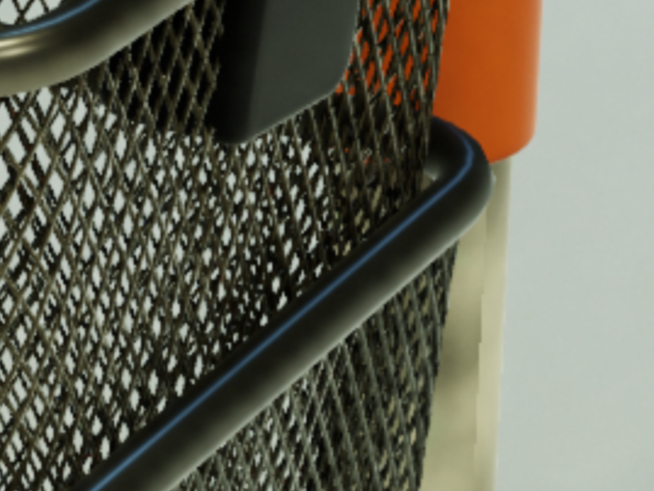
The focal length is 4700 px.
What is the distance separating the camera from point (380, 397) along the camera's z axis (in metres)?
0.408

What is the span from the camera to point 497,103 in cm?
49.6

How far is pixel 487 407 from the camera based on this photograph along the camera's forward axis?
515 mm

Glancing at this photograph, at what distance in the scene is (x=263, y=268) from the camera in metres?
0.385

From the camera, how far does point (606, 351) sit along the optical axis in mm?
627

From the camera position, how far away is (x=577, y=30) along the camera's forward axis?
2.395 ft

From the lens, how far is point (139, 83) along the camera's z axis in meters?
0.353

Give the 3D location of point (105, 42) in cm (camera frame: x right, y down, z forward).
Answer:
(-1.6, -1.5, 33.9)

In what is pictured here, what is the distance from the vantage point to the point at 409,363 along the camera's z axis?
412 millimetres

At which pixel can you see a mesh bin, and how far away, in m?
[166, 433], 0.365 m
